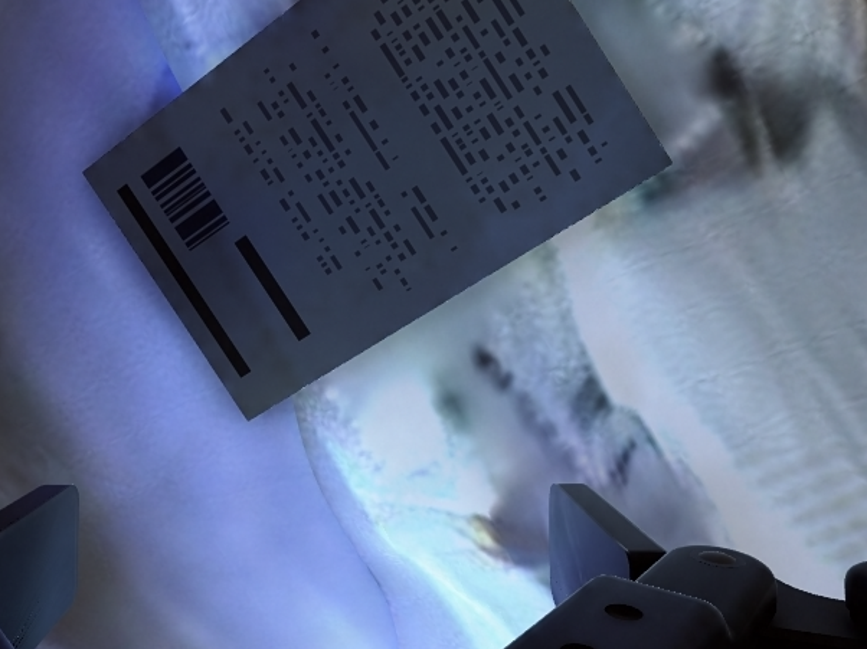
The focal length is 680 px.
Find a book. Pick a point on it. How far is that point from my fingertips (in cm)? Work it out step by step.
Where the fingertips would meet: pixel (317, 515), depth ≈ 13.8 cm
Book: pixel (402, 92), depth ≈ 25.7 cm
Forward = object depth − fingertip depth = 25.7 − 13.8 = 11.9 cm
Right of the fingertips ≈ 2.6 cm
Down from the fingertips ≈ -11.9 cm
Total distance = √(forward² + right² + down²) = √(11.9² + 2.6² + (-11.9)²) = 17.0 cm
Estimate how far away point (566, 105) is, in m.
0.247
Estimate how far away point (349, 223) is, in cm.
26.9
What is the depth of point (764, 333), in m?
0.253
